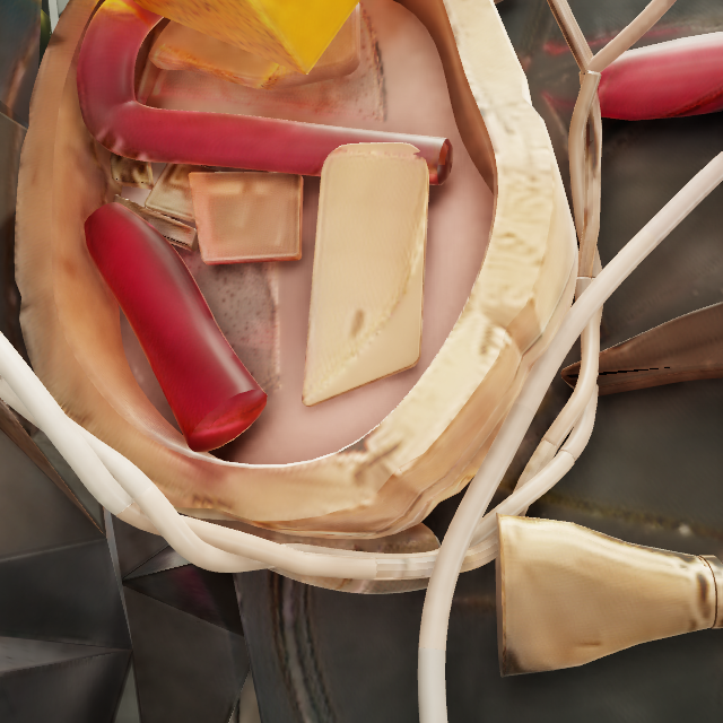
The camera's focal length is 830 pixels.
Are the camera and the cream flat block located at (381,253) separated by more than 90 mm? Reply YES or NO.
YES
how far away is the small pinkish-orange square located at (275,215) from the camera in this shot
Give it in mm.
179 mm
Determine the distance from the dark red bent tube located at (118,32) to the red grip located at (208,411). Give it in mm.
93 mm
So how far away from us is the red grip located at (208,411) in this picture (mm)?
156 mm
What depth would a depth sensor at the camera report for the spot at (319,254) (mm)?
168 mm
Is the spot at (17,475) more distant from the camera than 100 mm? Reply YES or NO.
YES
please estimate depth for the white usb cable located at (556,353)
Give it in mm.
155 mm
